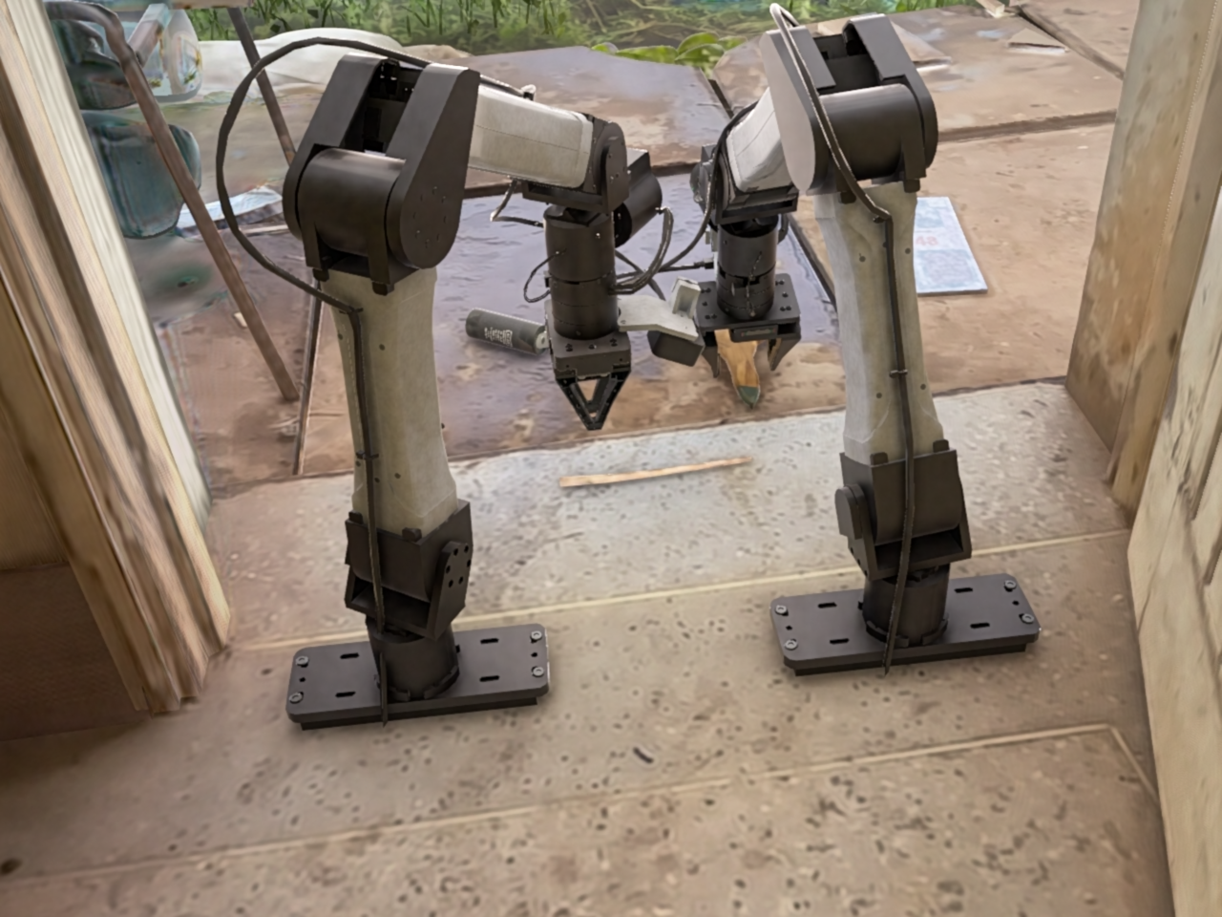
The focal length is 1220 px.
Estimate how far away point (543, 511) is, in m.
1.127
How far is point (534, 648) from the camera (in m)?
0.958
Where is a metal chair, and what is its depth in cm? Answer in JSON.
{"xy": [95, 10], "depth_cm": 108.6}
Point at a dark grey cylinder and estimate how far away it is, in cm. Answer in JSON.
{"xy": [507, 336], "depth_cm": 135.0}
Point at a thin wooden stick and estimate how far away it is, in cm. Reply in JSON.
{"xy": [586, 480], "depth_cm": 114.8}
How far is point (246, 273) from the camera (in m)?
1.561
